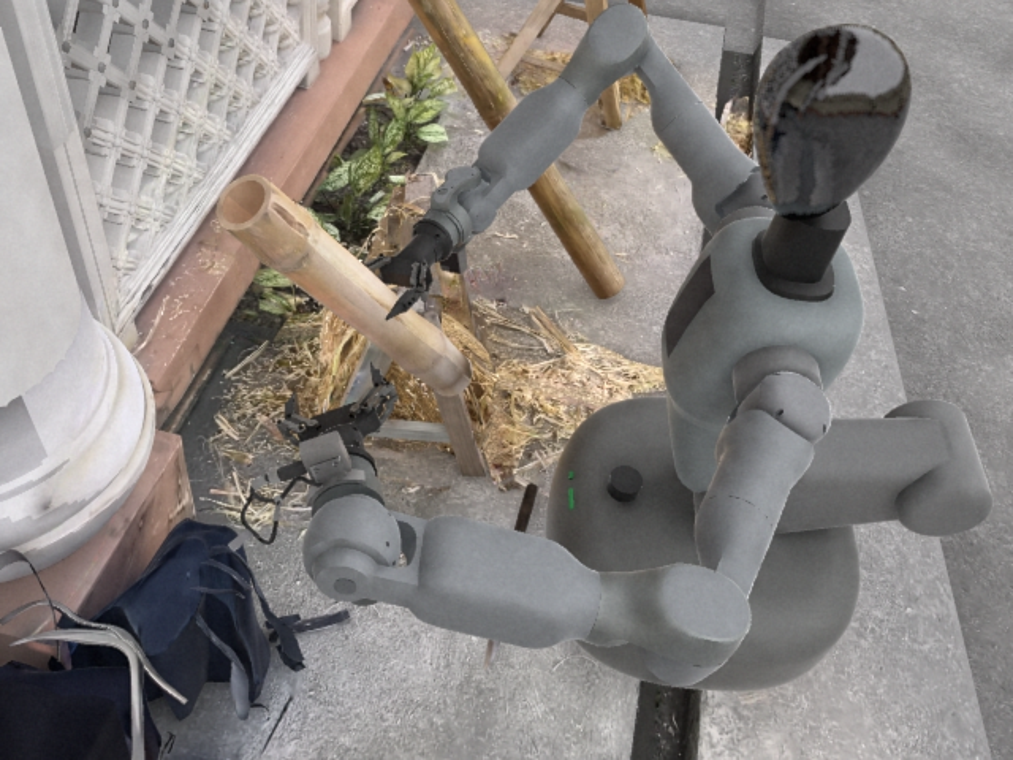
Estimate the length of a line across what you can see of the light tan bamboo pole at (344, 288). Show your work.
True size ≈ 7.7 cm
Edge pixels: (327, 308), (365, 266)
Size in the image = √((365 − 327)² + (308 − 266)²) = 57 px
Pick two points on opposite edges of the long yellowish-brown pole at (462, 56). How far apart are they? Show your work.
True size ≈ 8.1 cm
Edge pixels: (449, 65), (482, 44)
Size in the image = √((482 − 449)² + (65 − 44)²) = 39 px
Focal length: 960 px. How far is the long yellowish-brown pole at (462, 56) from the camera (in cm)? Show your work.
Distance = focal length × true size ÷ size in the image = 960 × 8.1 ÷ 39 = 199.4 cm
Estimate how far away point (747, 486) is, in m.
1.090
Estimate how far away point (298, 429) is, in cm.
108.2
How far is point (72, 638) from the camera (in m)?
1.308
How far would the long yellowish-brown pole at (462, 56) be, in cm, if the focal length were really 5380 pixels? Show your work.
Distance = focal length × true size ÷ size in the image = 5380 × 8.1 ÷ 39 = 1117.4 cm
